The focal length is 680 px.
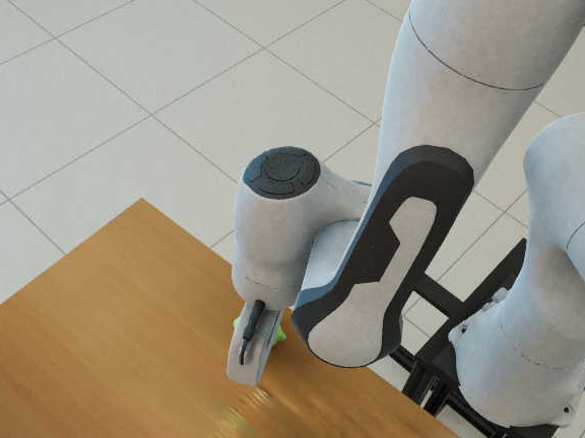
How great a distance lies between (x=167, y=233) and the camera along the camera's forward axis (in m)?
0.963

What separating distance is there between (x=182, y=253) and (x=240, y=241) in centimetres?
29.6

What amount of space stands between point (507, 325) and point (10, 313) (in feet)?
1.993

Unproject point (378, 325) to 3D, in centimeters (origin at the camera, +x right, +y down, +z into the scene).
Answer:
(7.2, 9.0, 57.2)

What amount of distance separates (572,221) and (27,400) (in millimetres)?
629

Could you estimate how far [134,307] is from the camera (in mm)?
887

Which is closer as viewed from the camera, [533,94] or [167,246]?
[533,94]

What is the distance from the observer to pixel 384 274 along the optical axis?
0.533 m

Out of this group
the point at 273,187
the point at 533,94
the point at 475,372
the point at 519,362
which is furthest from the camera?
the point at 475,372

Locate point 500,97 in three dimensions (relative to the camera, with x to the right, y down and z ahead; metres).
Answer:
(0.137, -0.080, 0.449)

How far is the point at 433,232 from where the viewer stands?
0.499 m

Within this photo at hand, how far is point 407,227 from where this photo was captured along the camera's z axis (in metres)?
0.499

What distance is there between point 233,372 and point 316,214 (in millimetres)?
218

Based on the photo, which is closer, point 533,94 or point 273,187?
point 533,94

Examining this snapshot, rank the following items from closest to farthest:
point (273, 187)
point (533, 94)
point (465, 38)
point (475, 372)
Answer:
1. point (465, 38)
2. point (533, 94)
3. point (273, 187)
4. point (475, 372)

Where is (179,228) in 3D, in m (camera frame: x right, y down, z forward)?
(-0.160, 0.014, 0.970)

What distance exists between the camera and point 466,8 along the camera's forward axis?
1.361 ft

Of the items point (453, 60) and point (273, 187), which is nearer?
point (453, 60)

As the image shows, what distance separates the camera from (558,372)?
0.771 m

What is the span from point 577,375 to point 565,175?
0.980ft

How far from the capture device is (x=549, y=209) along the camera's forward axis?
65.8 cm

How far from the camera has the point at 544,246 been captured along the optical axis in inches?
27.11

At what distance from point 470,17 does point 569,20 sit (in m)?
0.058
